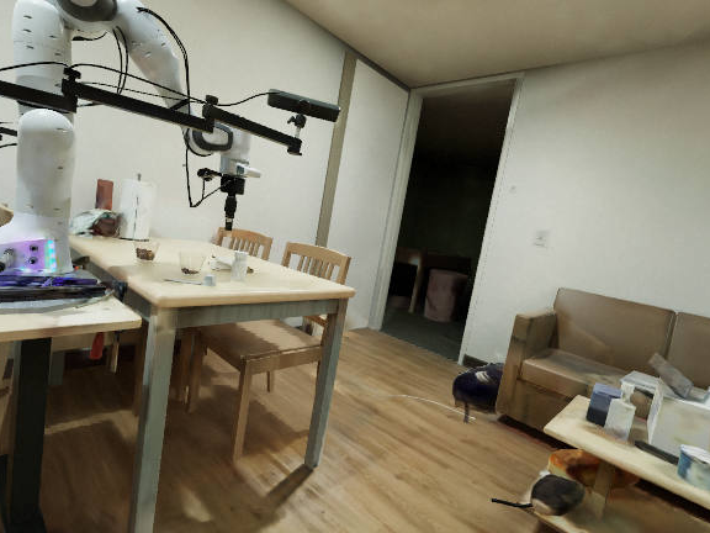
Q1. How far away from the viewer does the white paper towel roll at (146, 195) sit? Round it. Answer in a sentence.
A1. Its depth is about 174 cm.

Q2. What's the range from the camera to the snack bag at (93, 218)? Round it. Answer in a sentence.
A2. Its depth is about 161 cm.

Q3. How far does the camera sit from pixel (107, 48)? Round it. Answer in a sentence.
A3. Its depth is about 180 cm.

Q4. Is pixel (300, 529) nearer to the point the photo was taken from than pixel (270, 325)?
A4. Yes

